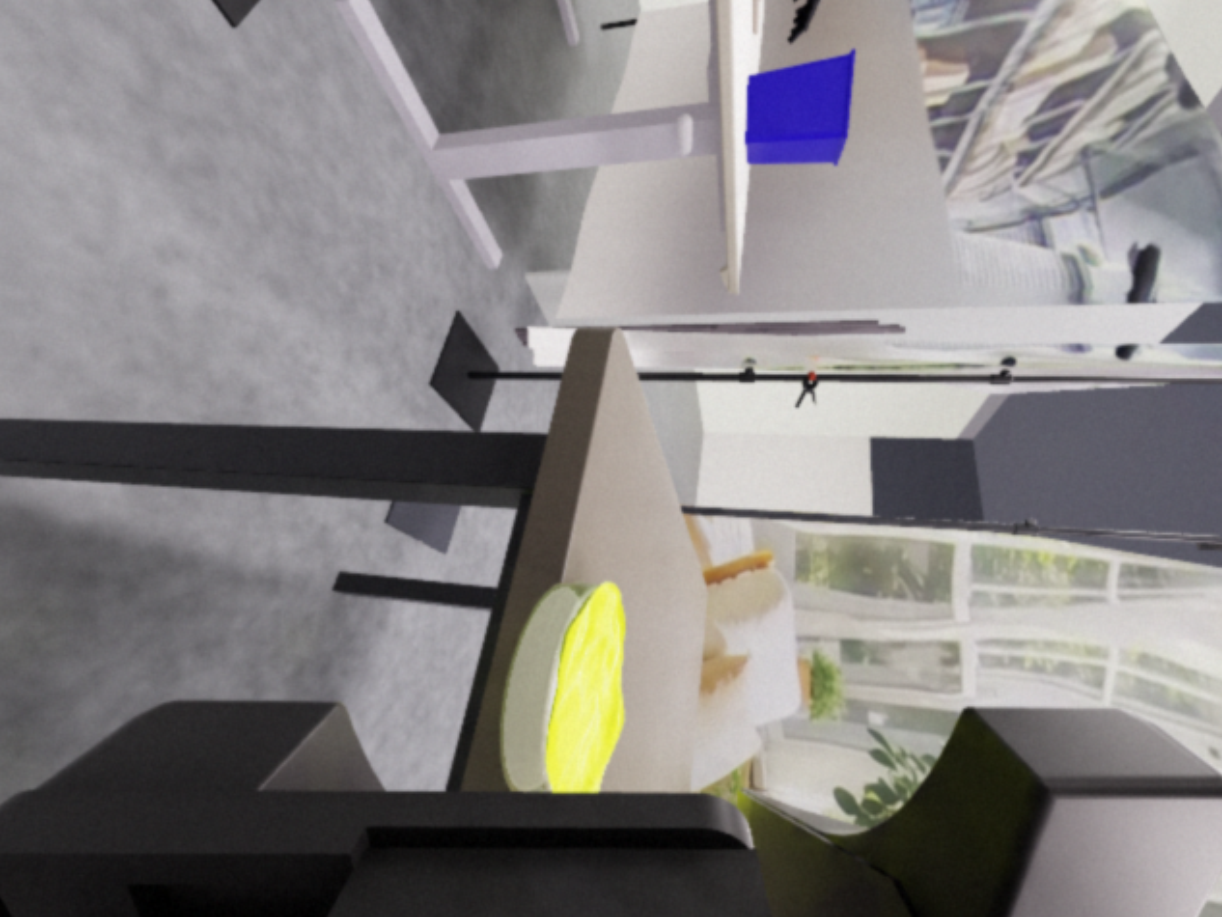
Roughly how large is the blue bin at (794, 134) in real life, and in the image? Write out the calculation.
Actual size ≈ 24.4 cm
Edges: (747, 104), (849, 107)
Size in pixels = √((849 − 747)² + (107 − 104)²) = 102 px
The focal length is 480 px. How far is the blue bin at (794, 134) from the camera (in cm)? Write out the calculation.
Distance = focal length × actual size ÷ size in pixels = 480 × 24.4 ÷ 102 = 114.8 cm
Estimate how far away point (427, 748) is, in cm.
129.0
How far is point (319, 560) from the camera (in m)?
0.938
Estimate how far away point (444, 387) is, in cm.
126.5
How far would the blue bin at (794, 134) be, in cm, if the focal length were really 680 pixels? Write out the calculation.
Distance = focal length × actual size ÷ size in pixels = 680 × 24.4 ÷ 102 = 162.7 cm
